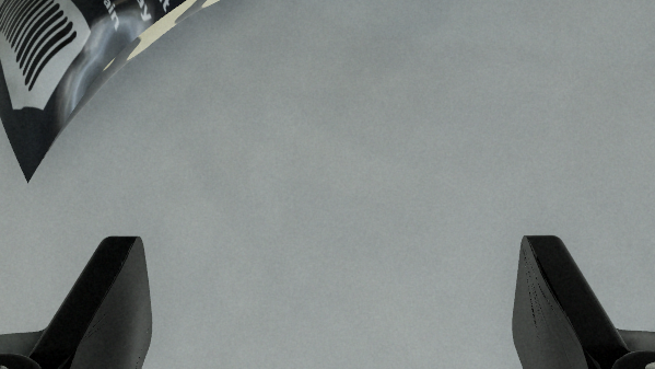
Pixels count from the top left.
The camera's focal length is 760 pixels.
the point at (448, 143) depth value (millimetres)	199
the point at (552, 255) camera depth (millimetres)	124
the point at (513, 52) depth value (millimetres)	196
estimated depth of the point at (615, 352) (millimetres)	100
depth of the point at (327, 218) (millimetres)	204
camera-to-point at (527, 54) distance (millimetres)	196
